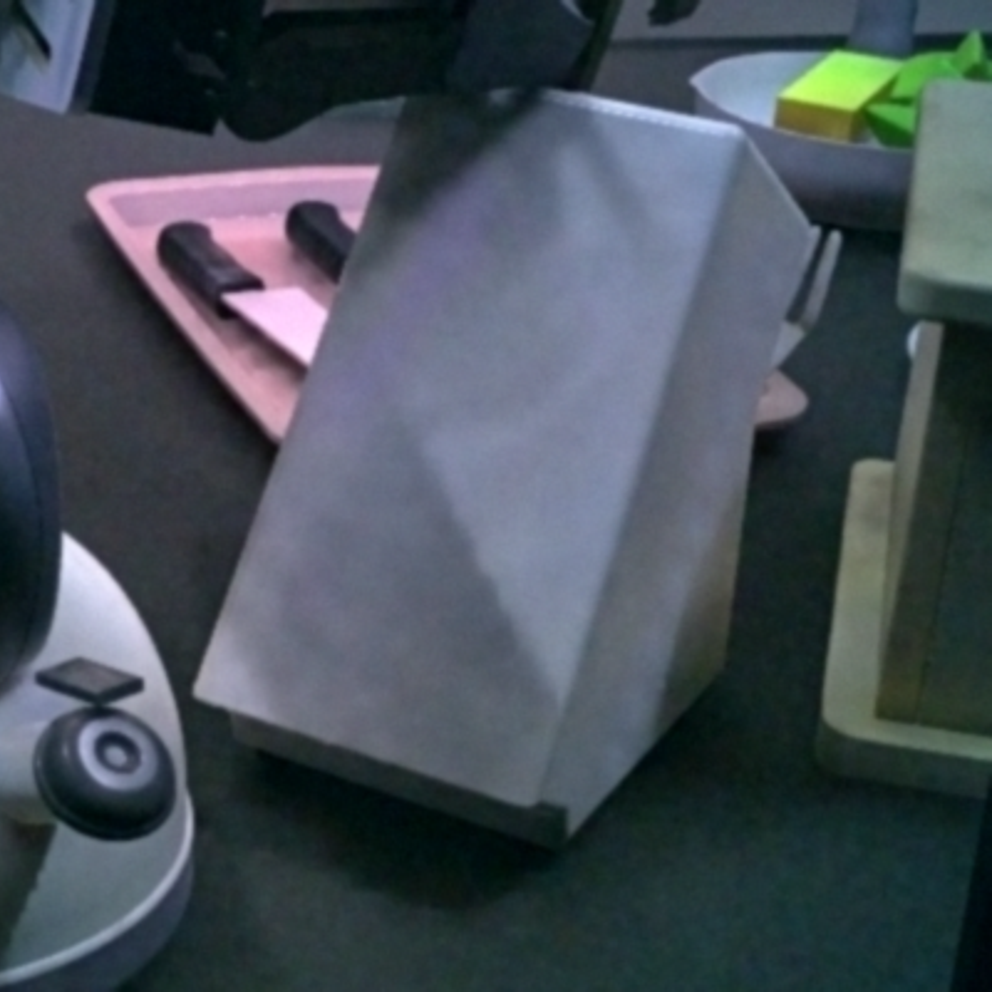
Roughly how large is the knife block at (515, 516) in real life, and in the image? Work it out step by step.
Physical size ≈ 14.2 cm
Endpoints: (414, 801), (662, 110)
Size in the image = √((662 - 414)² + (801 - 110)²) = 734 px
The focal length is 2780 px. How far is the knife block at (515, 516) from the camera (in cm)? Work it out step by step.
Depth = focal length × physical size / size in the image = 2780 × 14.2 / 734 = 53.8 cm
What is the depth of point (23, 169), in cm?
91.7
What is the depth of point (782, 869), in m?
0.542
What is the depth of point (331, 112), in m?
0.987
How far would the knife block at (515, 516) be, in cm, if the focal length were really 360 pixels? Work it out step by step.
Depth = focal length × physical size / size in the image = 360 × 14.2 / 734 = 7.0 cm
